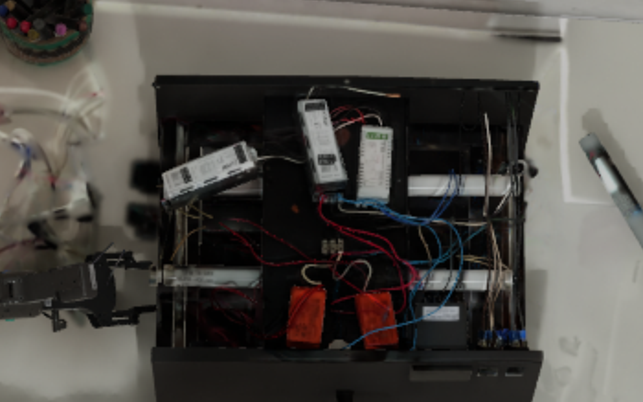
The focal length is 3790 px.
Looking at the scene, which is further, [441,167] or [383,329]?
[441,167]

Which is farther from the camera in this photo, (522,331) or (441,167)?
(441,167)

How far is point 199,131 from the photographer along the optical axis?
181.24 inches

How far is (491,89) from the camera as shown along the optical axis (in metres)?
4.482

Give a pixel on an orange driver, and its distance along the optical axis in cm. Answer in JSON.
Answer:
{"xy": [304, 320], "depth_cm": 440.6}

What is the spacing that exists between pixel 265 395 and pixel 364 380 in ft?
0.452

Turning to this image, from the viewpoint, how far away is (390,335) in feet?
14.445

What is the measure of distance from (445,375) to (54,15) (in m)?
0.706

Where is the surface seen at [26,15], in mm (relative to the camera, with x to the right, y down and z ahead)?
(-362, -228, 4657)

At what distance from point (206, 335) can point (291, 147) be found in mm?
248

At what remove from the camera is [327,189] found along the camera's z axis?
4463mm

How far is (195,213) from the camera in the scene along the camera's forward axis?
457.7cm

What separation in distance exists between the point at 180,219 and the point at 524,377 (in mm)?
464

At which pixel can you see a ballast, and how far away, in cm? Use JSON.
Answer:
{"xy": [327, 169], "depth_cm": 444.5}

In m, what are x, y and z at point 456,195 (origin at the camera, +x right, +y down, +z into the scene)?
(0.159, -0.006, 4.473)

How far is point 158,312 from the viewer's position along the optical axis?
4539 millimetres

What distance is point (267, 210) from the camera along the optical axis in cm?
448.2

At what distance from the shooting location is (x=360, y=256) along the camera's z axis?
4.467m
